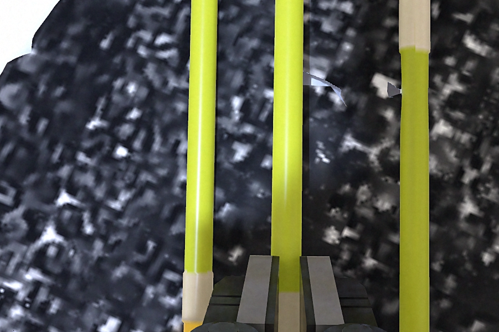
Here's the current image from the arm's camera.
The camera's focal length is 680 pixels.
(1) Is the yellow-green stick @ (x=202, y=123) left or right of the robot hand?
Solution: Left
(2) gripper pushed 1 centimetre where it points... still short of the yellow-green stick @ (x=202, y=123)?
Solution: Yes
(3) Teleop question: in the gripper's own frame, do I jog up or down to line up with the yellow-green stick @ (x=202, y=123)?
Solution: Up
